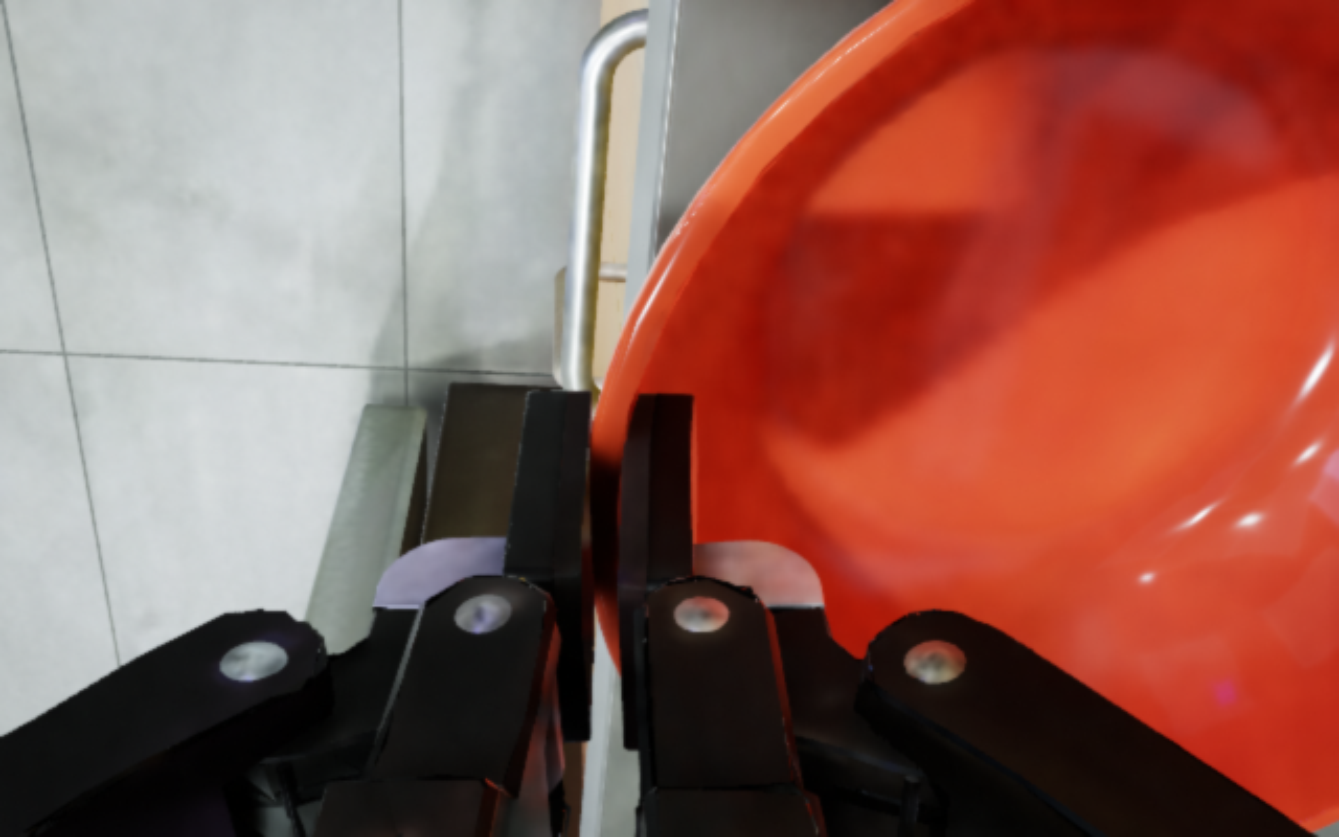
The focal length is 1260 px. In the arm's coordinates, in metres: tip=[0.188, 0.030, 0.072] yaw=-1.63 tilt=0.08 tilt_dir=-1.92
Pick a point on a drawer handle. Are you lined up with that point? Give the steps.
Drawer handle: at (593, 162)
Spot straight below the gripper: (590, 97)
Error right in the image ≈ 0.000 m
Error up in the image ≈ -0.015 m
Image right, in the arm's axes = (cos(yaw), sin(yaw)) = (cos(-1.63), sin(-1.63)) = (-0.059, -0.998)
Image up, in the arm's axes = (-sin(yaw), cos(yaw)) = (0.998, -0.059)
Move = error right * image right + error up * image up = 0.000 * (-0.059, -0.998) + (-0.015) * (0.998, -0.059) = (-0.015, 0.001) m
Goal = tip + move = (0.188, 0.030) + (-0.015, 0.001) = (0.173, 0.031) m
Distance to move = sqrt((-0.015)^2 + 0.001^2) = 0.015 m
Lined up (within 0.02 m)? 0.015 < 0.02, so yes
